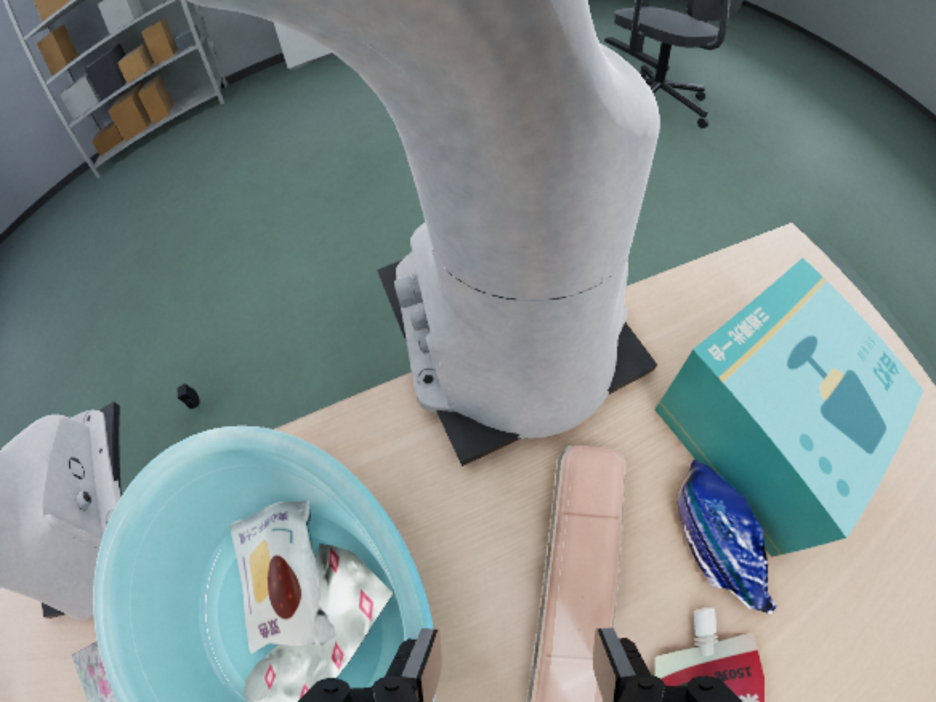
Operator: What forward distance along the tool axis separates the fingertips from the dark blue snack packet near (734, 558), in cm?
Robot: 9.4 centimeters
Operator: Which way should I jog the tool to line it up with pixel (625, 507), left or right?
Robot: right
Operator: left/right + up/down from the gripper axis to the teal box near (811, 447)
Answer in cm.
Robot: right: 17.4 centimeters, up: 6.8 centimeters
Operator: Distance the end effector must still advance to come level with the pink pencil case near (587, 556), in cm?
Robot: 10.2 centimeters
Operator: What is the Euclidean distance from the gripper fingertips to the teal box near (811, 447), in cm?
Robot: 19.6 centimeters
